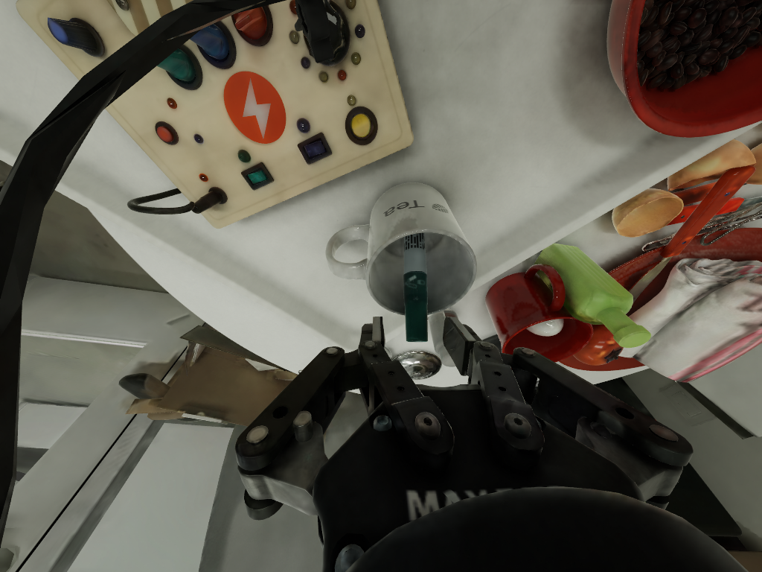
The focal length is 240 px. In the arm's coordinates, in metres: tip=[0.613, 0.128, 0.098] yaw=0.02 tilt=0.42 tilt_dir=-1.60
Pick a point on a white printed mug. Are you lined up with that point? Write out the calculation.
White printed mug: at (446, 275)
Where the gripper would land: (410, 306)
Gap right in the picture ≈ 0.036 m
Gap up in the picture ≈ -0.001 m
Picture right, in the arm's axes = (cos(yaw), sin(yaw)) = (cos(0.02), sin(0.02)) = (1.000, 0.020)
Picture up, in the arm's axes = (-sin(yaw), cos(yaw)) = (-0.020, 1.000)
Move = gap right * picture right + gap up * picture up = 0.036 * (1.000, 0.020) + (-0.001) * (-0.020, 1.000) = (0.036, 0.000) m
Goal = tip + move = (0.613, 0.128) + (0.036, 0.000) = (0.649, 0.128) m
Distance to move = sqrt(0.036^2 + 0.000^2) = 0.036 m
Lined up (within 0.02 m)? 0.036 >= 0.02, so no
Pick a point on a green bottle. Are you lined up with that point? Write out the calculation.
Green bottle: at (605, 305)
Where the gripper would land: (410, 306)
Gap right in the picture ≈ 0.173 m
Gap up in the picture ≈ -0.009 m
Picture right, in the arm's axes = (cos(yaw), sin(yaw)) = (cos(0.02), sin(0.02)) = (1.000, 0.020)
Picture up, in the arm's axes = (-sin(yaw), cos(yaw)) = (-0.020, 1.000)
Move = gap right * picture right + gap up * picture up = 0.173 * (1.000, 0.020) + (-0.009) * (-0.020, 1.000) = (0.173, -0.006) m
Goal = tip + move = (0.613, 0.128) + (0.173, -0.006) = (0.786, 0.122) m
Distance to move = sqrt(0.173^2 + (-0.006)^2) = 0.173 m
Lined up (within 0.02 m)? 0.173 >= 0.02, so no
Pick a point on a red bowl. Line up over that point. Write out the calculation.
Red bowl: at (729, 103)
Where the gripper would land: (410, 306)
Gap right in the picture ≈ 0.200 m
Gap up in the picture ≈ 0.129 m
Picture right, in the arm's axes = (cos(yaw), sin(yaw)) = (cos(0.02), sin(0.02)) = (1.000, 0.020)
Picture up, in the arm's axes = (-sin(yaw), cos(yaw)) = (-0.020, 1.000)
Move = gap right * picture right + gap up * picture up = 0.200 * (1.000, 0.020) + 0.129 * (-0.020, 1.000) = (0.197, 0.133) m
Goal = tip + move = (0.613, 0.128) + (0.197, 0.133) = (0.810, 0.261) m
Distance to move = sqrt(0.197^2 + 0.133^2) = 0.238 m
Lined up before the move (within 0.02 m)? 0.238 >= 0.02, so no
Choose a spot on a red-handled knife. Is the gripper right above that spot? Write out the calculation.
Red-handled knife: at (718, 196)
Where the gripper would land: (410, 306)
Gap right in the picture ≈ 0.250 m
Gap up in the picture ≈ 0.070 m
Picture right, in the arm's axes = (cos(yaw), sin(yaw)) = (cos(0.02), sin(0.02)) = (1.000, 0.020)
Picture up, in the arm's axes = (-sin(yaw), cos(yaw)) = (-0.020, 1.000)
Move = gap right * picture right + gap up * picture up = 0.250 * (1.000, 0.020) + 0.070 * (-0.020, 1.000) = (0.249, 0.075) m
Goal = tip + move = (0.613, 0.128) + (0.249, 0.075) = (0.862, 0.203) m
Distance to move = sqrt(0.249^2 + 0.075^2) = 0.260 m
Lined up (within 0.02 m)? 0.260 >= 0.02, so no
